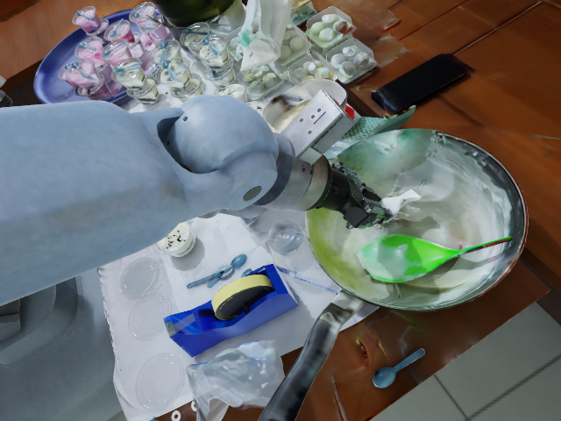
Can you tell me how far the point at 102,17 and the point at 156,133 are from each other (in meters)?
1.14

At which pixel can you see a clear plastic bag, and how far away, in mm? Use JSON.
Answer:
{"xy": [256, 361], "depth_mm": 455}

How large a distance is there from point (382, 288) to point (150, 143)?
38.1cm

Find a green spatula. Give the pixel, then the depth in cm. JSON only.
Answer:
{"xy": [424, 256], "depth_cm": 49.8}

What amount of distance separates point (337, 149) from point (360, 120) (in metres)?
0.09

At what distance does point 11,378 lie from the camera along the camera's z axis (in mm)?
790

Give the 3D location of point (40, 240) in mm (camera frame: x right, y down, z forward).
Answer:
(-121, 15, 174)

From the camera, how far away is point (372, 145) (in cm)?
54.6

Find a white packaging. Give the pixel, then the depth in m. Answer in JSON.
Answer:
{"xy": [265, 24], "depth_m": 0.669}

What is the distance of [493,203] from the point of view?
476 mm

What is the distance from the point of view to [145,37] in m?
1.05

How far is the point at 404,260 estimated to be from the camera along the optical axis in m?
0.51

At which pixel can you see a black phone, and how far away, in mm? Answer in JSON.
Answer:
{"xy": [419, 89], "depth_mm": 667}

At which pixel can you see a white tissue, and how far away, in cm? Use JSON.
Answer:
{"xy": [394, 203], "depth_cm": 50.7}

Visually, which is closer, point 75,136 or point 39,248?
point 39,248

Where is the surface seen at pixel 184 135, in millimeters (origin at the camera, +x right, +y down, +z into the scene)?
(-75, -58, 268)

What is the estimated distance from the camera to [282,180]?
0.32m

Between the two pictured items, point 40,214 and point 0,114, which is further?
point 0,114

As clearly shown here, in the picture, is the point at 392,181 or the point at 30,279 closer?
the point at 30,279

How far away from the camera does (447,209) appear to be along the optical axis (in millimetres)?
529

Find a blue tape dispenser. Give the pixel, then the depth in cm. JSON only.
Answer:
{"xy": [204, 328], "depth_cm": 48.5}

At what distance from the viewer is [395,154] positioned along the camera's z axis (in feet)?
1.82
